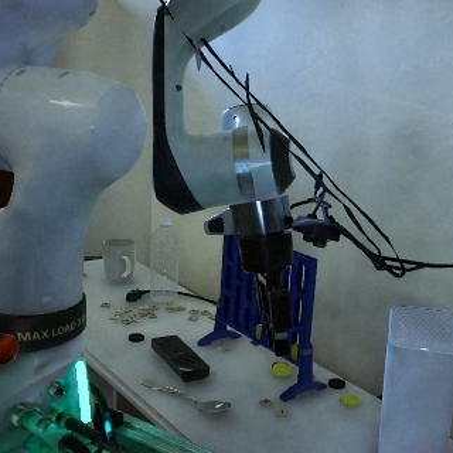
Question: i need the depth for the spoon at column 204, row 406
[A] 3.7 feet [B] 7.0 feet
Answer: [A] 3.7 feet

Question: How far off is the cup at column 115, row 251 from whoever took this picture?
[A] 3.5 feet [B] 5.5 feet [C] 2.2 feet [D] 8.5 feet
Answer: [B] 5.5 feet

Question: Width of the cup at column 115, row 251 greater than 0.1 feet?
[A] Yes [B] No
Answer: [A] Yes

